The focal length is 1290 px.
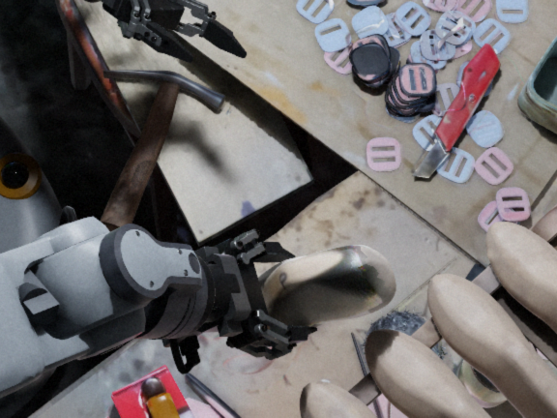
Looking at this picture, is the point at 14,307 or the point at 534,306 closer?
the point at 14,307

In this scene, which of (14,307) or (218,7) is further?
(218,7)

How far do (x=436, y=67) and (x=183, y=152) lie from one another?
337mm

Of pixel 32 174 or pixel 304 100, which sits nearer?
pixel 304 100

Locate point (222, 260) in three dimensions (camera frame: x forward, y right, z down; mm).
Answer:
(1078, -46, 43)

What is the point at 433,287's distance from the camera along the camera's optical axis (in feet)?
4.053

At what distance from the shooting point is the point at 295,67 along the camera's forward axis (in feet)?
5.244

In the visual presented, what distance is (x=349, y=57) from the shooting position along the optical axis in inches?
62.42

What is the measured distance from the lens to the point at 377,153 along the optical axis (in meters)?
1.562

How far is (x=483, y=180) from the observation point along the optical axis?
1562mm

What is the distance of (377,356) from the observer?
1213 millimetres

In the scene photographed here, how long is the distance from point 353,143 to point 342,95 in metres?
0.065

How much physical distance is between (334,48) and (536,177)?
0.968 ft

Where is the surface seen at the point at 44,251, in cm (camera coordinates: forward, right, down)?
(92.4, -16.7, 3.0)

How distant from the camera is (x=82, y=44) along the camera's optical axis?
1.708 m

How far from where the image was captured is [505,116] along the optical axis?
1.586m

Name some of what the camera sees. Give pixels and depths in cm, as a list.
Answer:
- light blue buckle (428, 147): 156.7 cm
